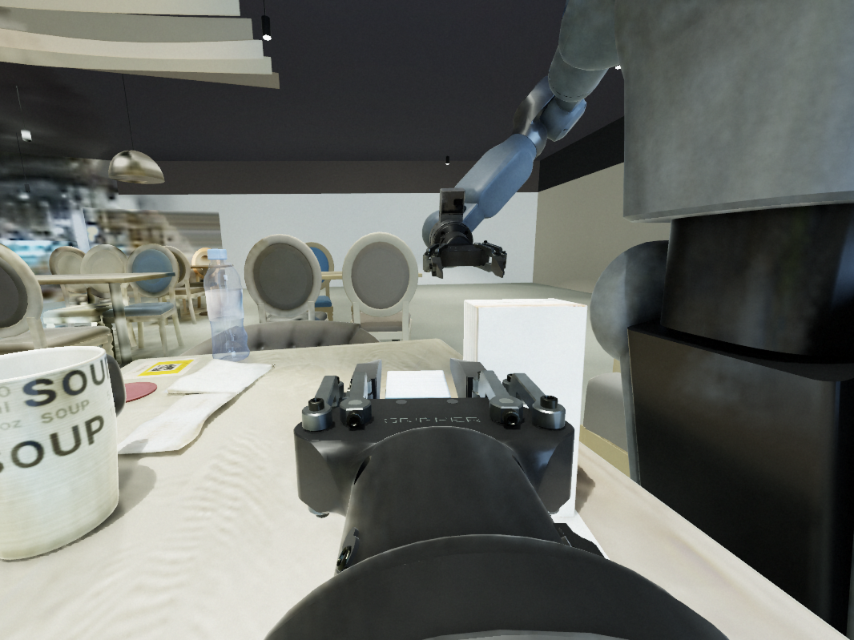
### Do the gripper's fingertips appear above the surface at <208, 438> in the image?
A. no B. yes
B.

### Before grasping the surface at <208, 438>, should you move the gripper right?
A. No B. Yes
A.

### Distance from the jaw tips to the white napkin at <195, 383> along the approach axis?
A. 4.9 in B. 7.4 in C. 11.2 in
C.

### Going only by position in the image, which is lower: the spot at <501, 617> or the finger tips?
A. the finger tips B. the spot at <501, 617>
B.

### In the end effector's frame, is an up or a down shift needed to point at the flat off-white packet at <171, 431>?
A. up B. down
B.

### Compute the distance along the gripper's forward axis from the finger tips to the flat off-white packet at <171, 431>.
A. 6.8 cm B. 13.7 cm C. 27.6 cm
B.

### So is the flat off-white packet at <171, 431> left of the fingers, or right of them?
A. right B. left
B.

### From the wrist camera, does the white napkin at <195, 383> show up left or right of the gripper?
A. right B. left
B.

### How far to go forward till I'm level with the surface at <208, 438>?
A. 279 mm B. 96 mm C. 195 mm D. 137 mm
D.

